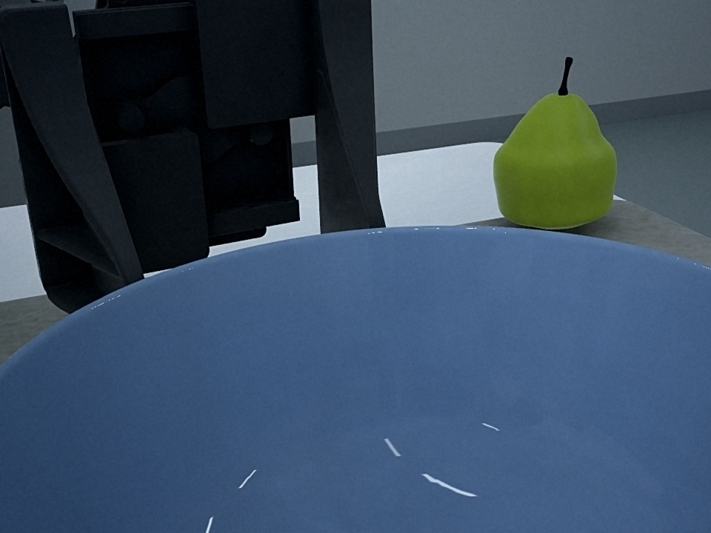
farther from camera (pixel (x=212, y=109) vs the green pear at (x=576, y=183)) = The green pear at (x=576, y=183).
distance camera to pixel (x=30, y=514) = 219 mm.
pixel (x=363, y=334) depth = 307 mm.
